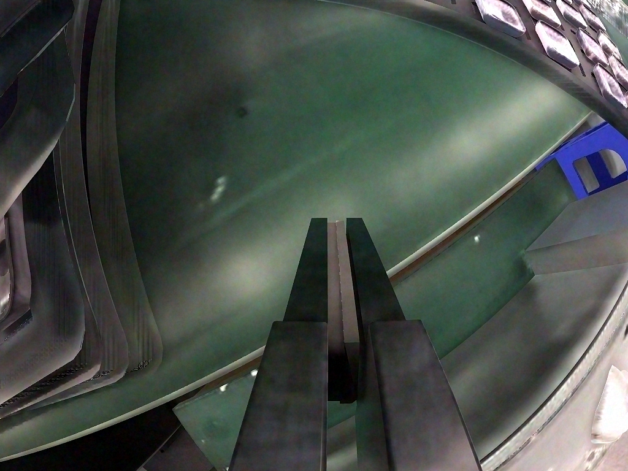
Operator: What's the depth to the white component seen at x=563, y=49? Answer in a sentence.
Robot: In camera coordinates, the white component seen at x=563, y=49 has a depth of 13.6 centimeters.
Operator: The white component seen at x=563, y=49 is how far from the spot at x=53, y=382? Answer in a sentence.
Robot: The direct distance between the spot at x=53, y=382 and the white component seen at x=563, y=49 works out to 37.3 centimeters.
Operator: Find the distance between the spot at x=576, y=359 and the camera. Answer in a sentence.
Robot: The distance from the camera to the spot at x=576, y=359 is 9.5 centimeters.
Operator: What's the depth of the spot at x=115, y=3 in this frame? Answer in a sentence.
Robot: Looking through the camera, the spot at x=115, y=3 is about 14.3 centimeters away.
